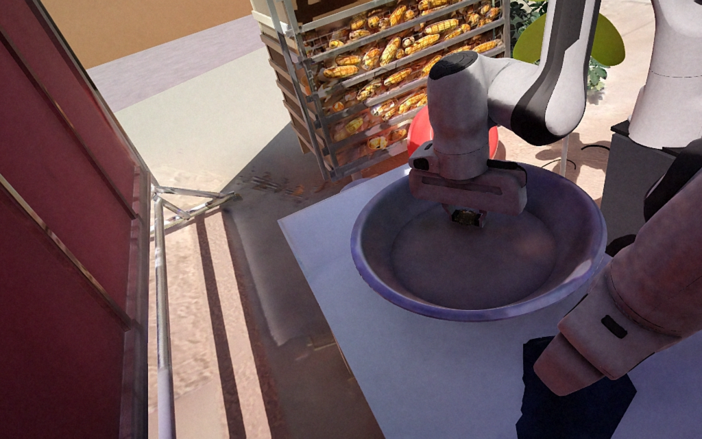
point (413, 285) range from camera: 68.1 centimetres
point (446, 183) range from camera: 71.0 centimetres
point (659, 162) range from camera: 82.4 centimetres
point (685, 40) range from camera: 70.9 centimetres
